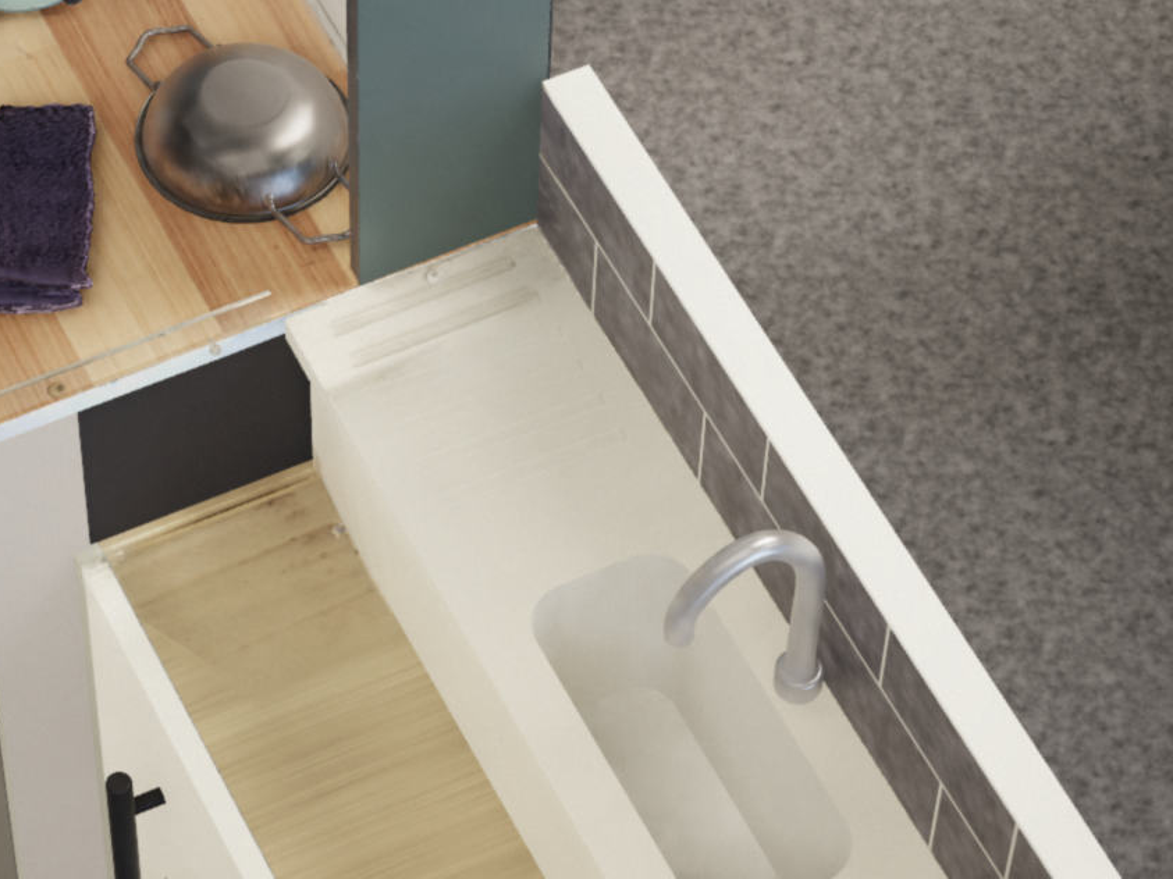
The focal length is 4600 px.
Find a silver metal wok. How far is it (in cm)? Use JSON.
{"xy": [248, 156], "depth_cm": 199.0}
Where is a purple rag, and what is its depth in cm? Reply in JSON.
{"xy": [7, 178], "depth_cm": 200.0}
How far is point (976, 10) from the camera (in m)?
2.870
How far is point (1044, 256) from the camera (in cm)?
275.4
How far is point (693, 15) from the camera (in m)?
2.865
